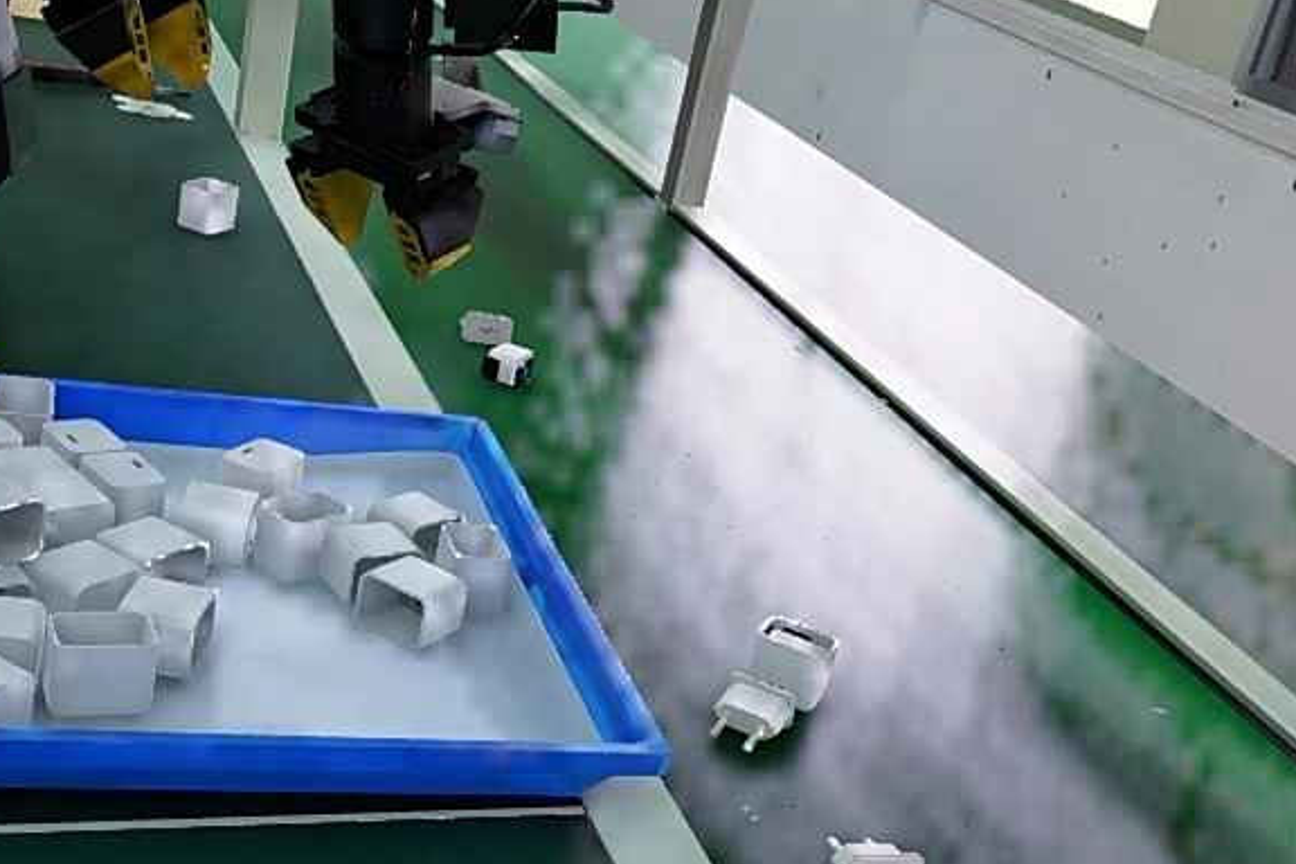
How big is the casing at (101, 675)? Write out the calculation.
Real size ≈ 4.2 cm
Opposite edges: (101, 612), (101, 714)
Size in pixels = 714 − 612 = 102 px
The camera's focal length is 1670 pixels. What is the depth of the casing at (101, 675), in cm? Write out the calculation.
Depth = focal length × real size / size in pixels = 1670 × 4.2 / 102 = 68.8 cm
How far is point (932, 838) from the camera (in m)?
0.775
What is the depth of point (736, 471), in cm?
113.6
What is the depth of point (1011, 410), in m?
1.410
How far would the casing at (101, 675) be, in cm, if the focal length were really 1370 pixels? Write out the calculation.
Depth = focal length × real size / size in pixels = 1370 × 4.2 / 102 = 56.4 cm
